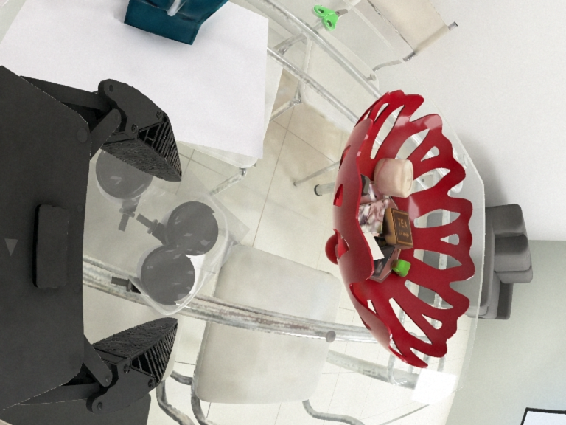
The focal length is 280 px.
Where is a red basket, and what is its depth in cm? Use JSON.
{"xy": [347, 188], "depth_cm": 20.4}
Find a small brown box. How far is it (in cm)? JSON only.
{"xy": [391, 224], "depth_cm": 33.5}
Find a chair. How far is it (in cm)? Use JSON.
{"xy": [412, 22], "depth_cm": 78.7}
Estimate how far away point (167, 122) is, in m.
0.145
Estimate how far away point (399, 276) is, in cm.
36.6
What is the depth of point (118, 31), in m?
0.198
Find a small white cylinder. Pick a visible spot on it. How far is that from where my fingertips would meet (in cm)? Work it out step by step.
Where the fingertips would meet: at (183, 250), depth ~ 19.5 cm
Small white cylinder: at (388, 178), depth ~ 34.0 cm
Ahead = object depth - fingertip depth = 34.0 - 19.5 = 14.5 cm
Right of the fingertips ~ 21.0 cm
Down from the fingertips ~ -7.1 cm
Distance = sqrt(ahead**2 + right**2 + down**2) = sqrt(14.5**2 + 21.0**2 + (-7.1)**2) = 26.5 cm
